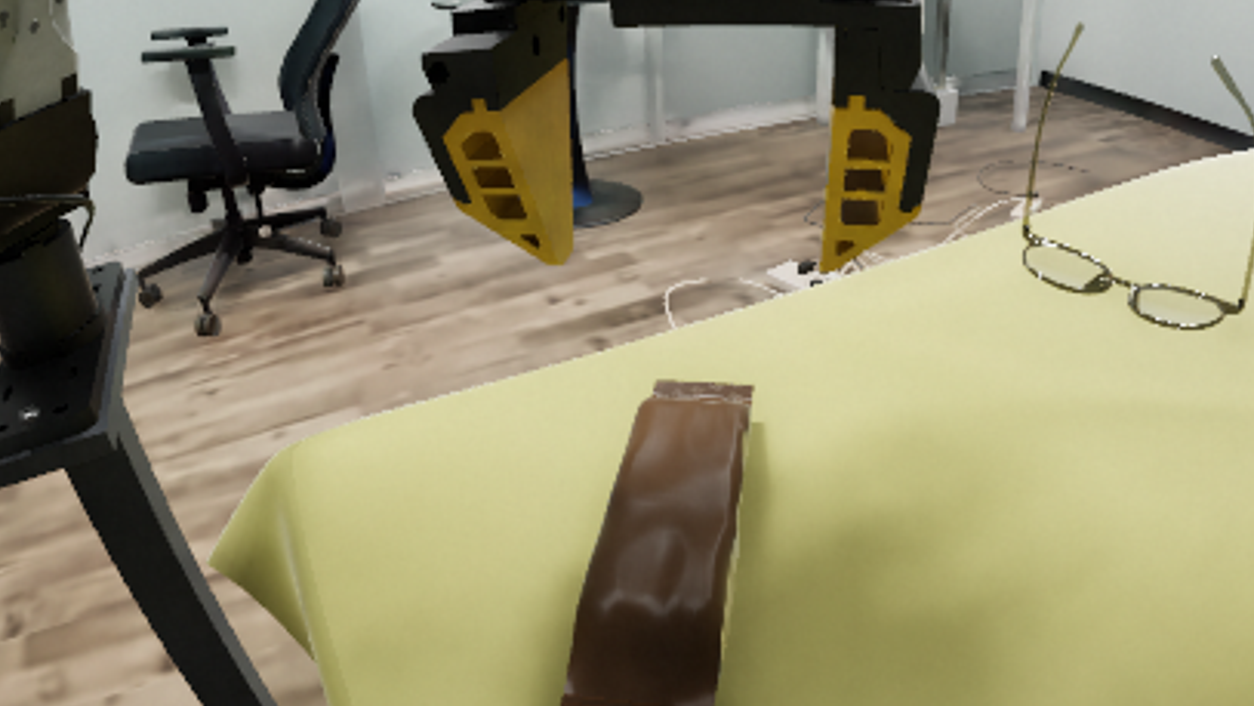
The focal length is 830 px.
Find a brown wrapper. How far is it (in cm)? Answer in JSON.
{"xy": [630, 645], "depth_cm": 21.4}
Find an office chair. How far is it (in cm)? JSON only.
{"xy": [217, 137], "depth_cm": 178.3}
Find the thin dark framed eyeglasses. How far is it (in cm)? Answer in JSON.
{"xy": [1079, 269], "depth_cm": 45.4}
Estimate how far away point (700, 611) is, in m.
0.217
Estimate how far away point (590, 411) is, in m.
0.352
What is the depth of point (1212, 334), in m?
0.394
